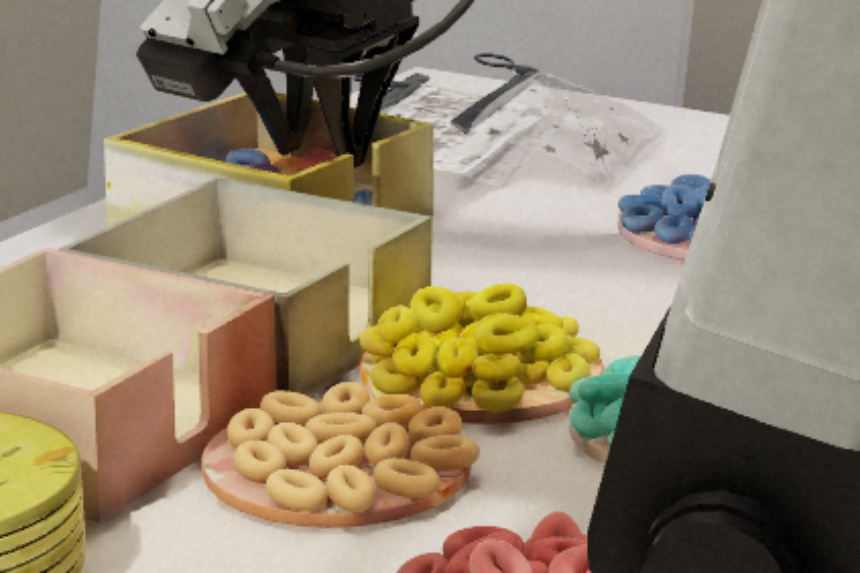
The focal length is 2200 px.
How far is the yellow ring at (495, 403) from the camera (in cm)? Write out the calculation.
Physical size ≈ 2.1 cm
Edge pixels: (471, 397), (524, 394)
Size in pixels = √((524 - 471)² + (397 - 394)²) = 53 px
Distance from the camera = focal length × physical size / size in pixels = 2200 × 2.1 / 53 = 87.2 cm
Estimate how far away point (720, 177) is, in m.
0.474
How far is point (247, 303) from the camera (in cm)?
87.3
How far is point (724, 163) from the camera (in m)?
0.473
